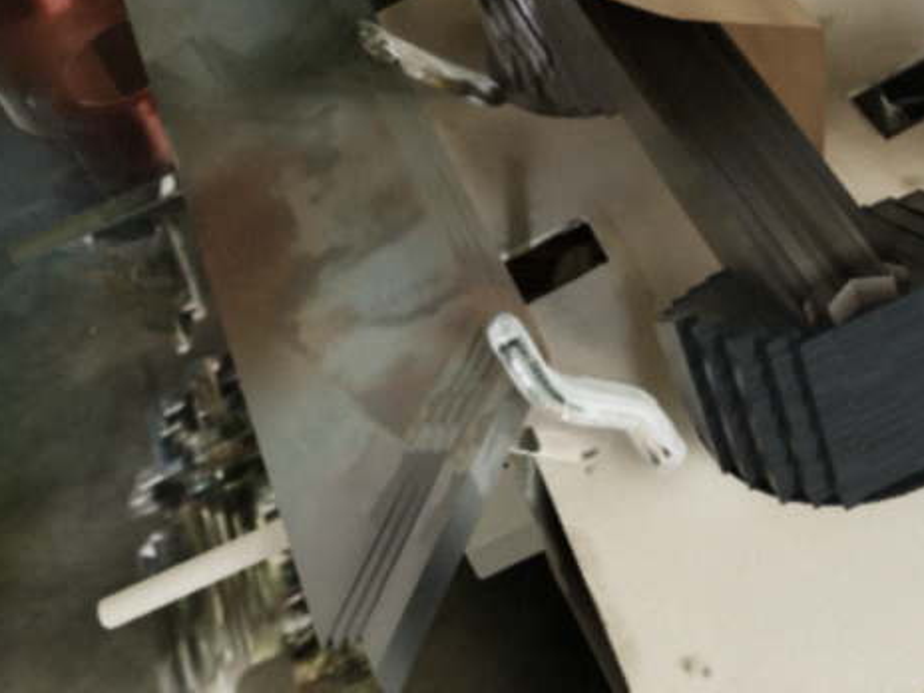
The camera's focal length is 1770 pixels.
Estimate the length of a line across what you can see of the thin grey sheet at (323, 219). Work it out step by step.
True size ≈ 7.6 cm
Edges: (201, 256), (429, 187)
Size in the image = √((429 - 201)² + (256 - 187)²) = 238 px
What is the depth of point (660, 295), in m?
0.542
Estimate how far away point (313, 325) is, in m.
0.516
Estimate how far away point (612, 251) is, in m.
0.562
